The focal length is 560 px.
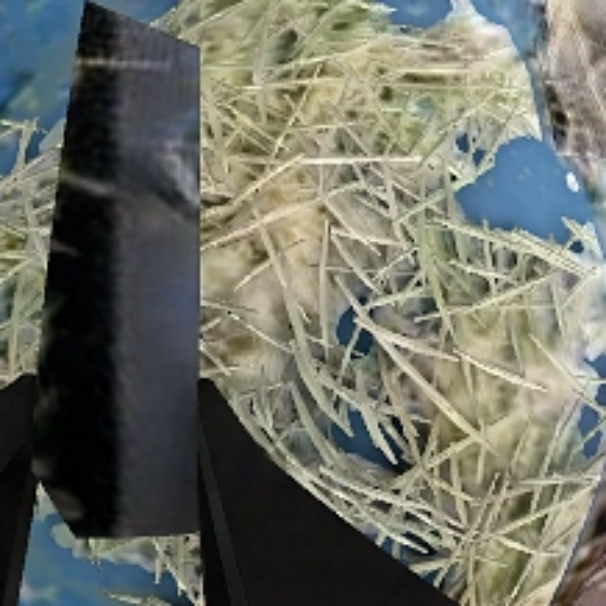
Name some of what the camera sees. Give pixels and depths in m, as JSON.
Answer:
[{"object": "dark flat bar", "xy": [120, 207], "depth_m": 0.109}]

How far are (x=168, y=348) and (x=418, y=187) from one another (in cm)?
14.7

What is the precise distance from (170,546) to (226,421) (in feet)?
0.400

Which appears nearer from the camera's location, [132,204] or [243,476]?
[243,476]

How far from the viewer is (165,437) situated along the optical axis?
0.342ft

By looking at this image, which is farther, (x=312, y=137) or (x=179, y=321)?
(x=312, y=137)

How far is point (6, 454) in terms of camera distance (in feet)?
0.273

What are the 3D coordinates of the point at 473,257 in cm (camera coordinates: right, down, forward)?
(6.9, -1.6, 22.2)

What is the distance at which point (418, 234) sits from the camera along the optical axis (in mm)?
216

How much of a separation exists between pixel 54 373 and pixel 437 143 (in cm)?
18.4

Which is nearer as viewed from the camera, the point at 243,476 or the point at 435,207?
the point at 243,476

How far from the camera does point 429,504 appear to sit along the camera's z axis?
205 mm

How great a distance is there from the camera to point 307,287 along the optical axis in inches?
8.19

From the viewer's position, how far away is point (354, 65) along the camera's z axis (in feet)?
0.753

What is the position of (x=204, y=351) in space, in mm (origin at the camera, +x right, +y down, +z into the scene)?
(-34, 17, 194)

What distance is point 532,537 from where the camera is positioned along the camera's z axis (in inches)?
8.27

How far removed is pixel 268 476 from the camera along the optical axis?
2.86 inches

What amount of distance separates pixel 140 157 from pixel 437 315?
137mm
